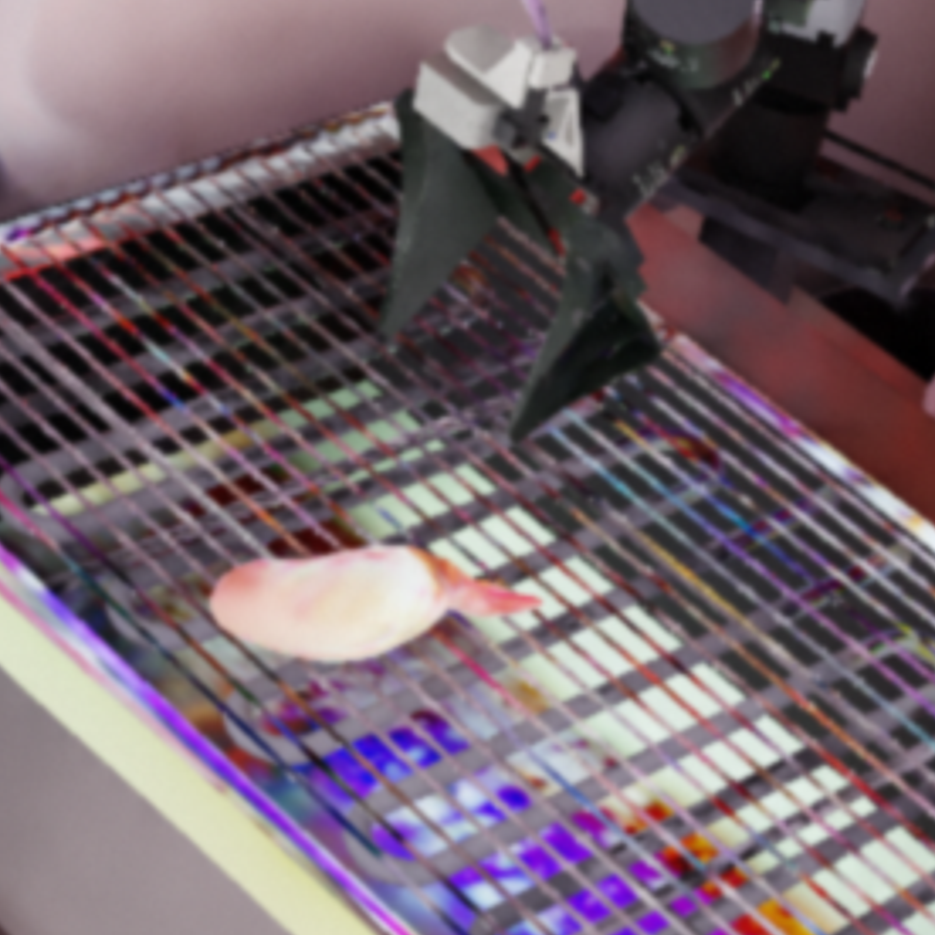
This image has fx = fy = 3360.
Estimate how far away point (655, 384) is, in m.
1.780
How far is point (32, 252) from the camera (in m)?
1.716
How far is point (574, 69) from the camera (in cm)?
146.8
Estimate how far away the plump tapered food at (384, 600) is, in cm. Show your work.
Real span ≈ 13.6 cm
Edge pixels: (217, 620), (504, 586)
Apparent span = √((504 - 217)² + (620 - 586)²) = 289 px
Distance from the camera = focal length × real span / apparent span = 3360 × 13.6 / 289 = 158.1 cm
